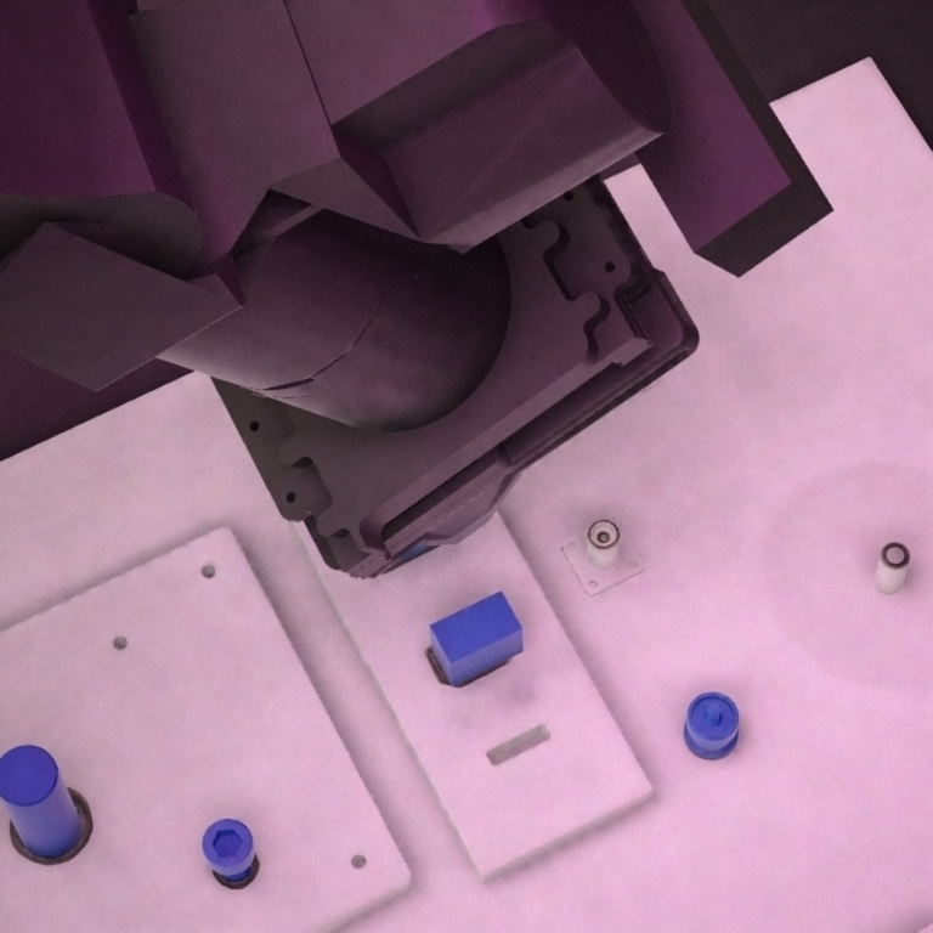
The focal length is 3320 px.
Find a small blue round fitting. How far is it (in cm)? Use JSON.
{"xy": [708, 708], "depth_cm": 85.0}
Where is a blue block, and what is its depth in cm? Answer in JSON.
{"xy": [473, 649], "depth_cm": 85.3}
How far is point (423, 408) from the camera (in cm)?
73.0
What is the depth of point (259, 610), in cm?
87.8
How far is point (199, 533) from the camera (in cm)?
89.6
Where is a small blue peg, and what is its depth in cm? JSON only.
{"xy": [232, 840], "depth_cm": 83.7}
